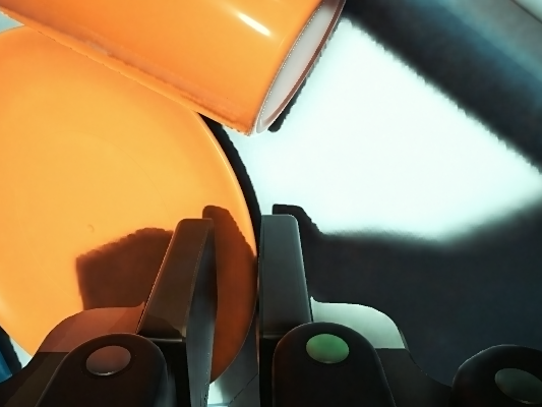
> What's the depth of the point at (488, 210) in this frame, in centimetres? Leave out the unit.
8.7
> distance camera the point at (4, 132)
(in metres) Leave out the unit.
0.122
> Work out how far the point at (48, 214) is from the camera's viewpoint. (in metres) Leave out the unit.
0.126
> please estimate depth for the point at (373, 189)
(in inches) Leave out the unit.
3.7
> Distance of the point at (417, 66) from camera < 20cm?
Yes.
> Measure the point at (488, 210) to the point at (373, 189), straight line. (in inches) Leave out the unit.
0.8
